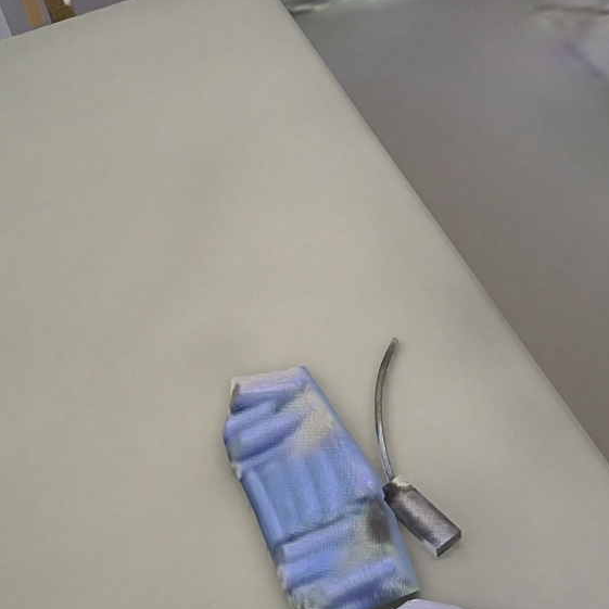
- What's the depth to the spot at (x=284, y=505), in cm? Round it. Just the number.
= 73
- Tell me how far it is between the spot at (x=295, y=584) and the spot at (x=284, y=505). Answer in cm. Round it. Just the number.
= 6
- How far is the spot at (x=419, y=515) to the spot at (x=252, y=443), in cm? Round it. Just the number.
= 13
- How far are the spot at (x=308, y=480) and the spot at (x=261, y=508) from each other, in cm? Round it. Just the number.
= 4
